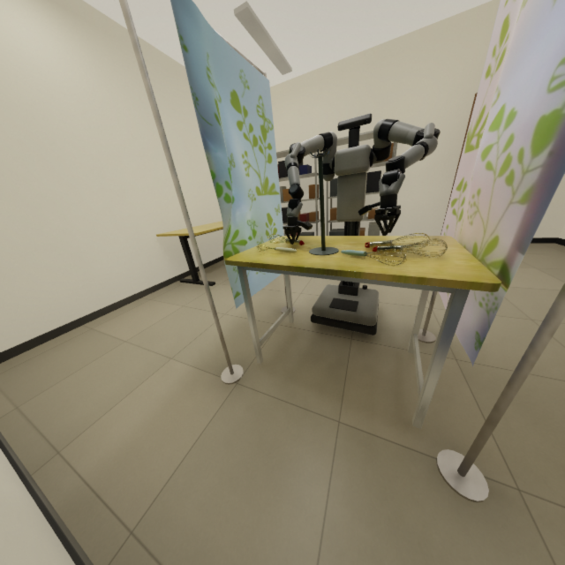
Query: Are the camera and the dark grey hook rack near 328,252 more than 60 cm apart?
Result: yes
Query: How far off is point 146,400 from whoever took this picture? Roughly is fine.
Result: Relative to the camera, point 146,400 sits at a depth of 108 cm.
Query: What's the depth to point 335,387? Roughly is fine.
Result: The image puts point 335,387 at a depth of 104 cm.
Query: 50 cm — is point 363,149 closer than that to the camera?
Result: no
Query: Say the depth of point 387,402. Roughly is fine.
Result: In this image, the depth of point 387,402 is roughly 94 cm.
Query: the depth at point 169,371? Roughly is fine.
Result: Point 169,371 is at a depth of 126 cm.
